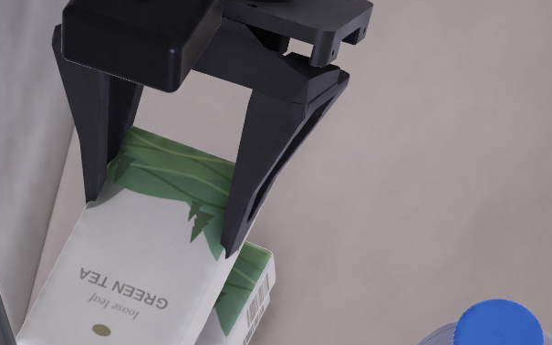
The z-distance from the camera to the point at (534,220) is 939 millimetres.
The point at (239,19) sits 780 millimetres from the camera.
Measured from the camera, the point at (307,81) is 778 millimetres away.
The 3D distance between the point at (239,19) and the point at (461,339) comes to 151 millimetres.
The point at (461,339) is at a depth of 698 millimetres.
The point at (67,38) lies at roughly 720 millimetres from the camera.
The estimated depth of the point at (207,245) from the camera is 827 millimetres.
